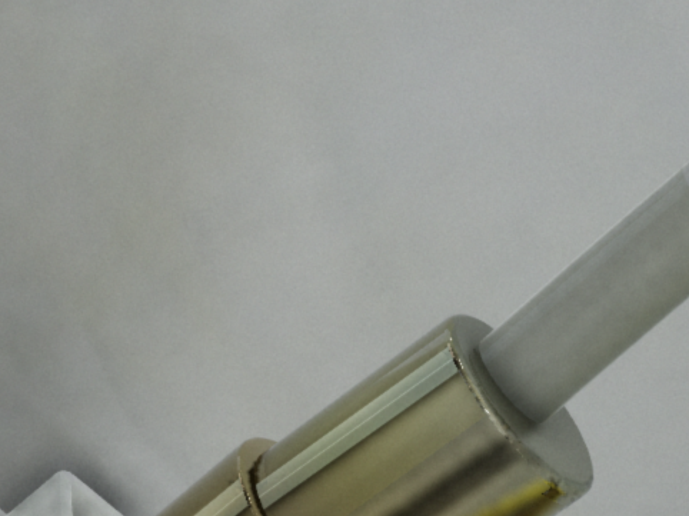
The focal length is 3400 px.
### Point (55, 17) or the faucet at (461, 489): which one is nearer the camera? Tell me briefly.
the faucet at (461, 489)

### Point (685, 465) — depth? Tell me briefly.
Looks like 81.5 cm.

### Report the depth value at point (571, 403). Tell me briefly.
Somewhere near 80.3 cm.

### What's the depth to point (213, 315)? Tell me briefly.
Looks like 78.3 cm.

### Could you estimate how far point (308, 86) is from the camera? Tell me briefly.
Roughly 75.5 cm from the viewpoint.

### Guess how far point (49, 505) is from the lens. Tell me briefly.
Estimated at 78.0 cm.

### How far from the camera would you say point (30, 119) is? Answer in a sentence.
That's 75.4 cm.

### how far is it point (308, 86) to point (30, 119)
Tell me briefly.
6.2 cm or so.

